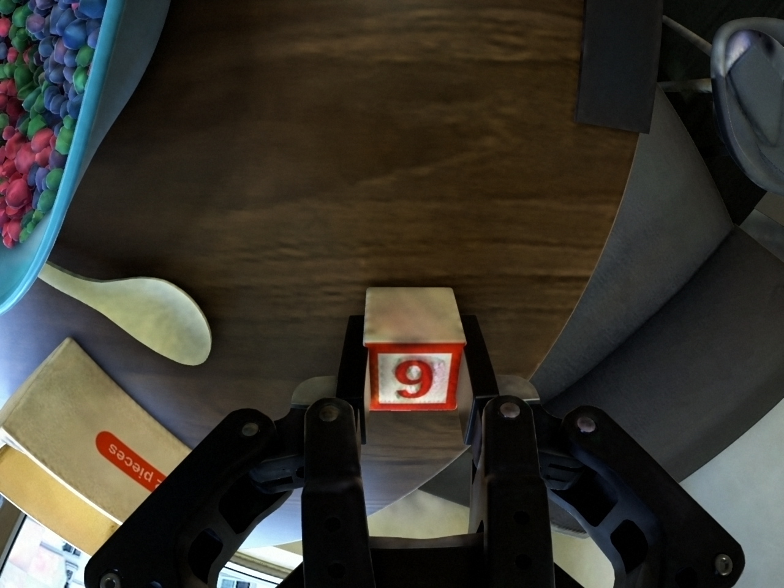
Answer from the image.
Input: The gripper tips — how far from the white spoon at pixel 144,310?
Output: 0.105 metres
